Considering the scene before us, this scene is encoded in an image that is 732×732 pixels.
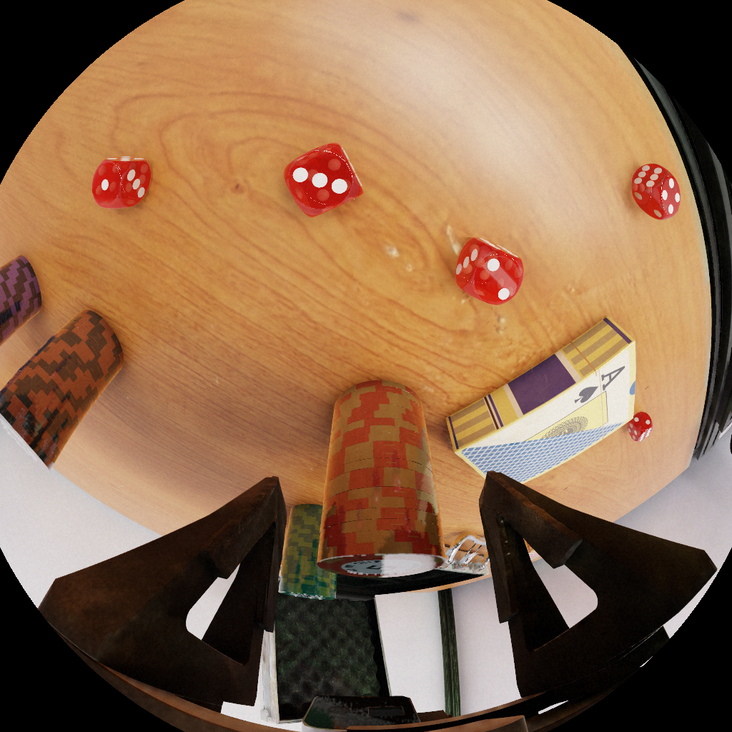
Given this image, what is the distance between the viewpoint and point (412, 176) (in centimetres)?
6.7

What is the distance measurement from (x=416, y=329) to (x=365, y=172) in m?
0.06

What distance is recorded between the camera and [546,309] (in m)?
0.09

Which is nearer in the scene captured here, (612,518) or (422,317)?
(422,317)

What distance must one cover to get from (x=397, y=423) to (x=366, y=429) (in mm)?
11

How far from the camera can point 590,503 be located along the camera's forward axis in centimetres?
23.3

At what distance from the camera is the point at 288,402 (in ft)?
0.40

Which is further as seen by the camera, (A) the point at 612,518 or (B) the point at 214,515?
(A) the point at 612,518

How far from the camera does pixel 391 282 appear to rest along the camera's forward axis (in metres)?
0.09

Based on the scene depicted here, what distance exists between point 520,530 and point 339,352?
0.09 metres

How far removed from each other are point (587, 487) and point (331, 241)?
0.30 meters

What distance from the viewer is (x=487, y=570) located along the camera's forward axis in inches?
11.36

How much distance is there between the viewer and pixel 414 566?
7.1cm

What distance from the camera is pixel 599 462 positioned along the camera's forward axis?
170 millimetres

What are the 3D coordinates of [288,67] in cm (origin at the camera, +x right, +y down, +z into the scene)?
(-2.2, -8.3, 4.4)

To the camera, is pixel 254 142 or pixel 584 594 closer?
pixel 254 142

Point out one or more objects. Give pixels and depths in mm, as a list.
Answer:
- red die (490,266): 67 mm

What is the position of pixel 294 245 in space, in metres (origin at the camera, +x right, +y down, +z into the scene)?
(-0.022, -0.037, 0.080)
